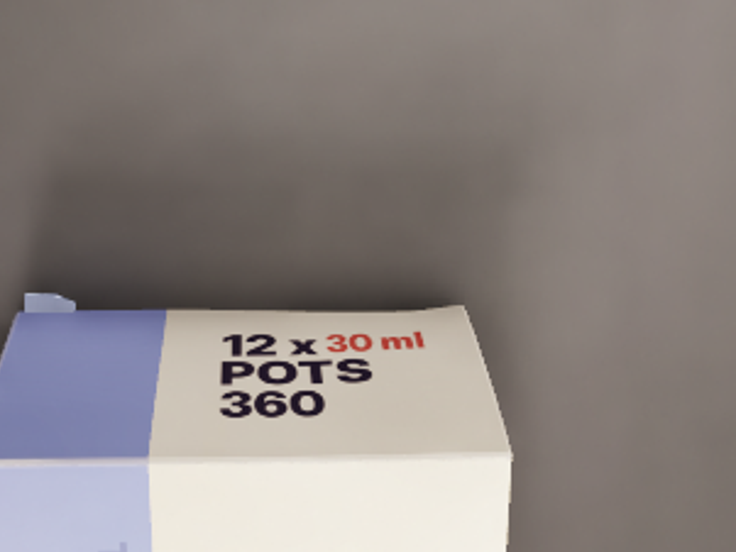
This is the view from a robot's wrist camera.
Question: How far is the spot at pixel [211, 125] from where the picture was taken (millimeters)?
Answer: 222

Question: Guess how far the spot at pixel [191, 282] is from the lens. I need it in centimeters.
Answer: 23.2

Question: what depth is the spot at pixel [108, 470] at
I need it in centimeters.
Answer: 19.5

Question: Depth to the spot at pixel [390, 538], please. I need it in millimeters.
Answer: 202

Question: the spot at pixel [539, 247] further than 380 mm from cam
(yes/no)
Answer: No.

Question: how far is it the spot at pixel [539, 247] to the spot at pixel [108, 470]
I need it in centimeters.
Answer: 7.9

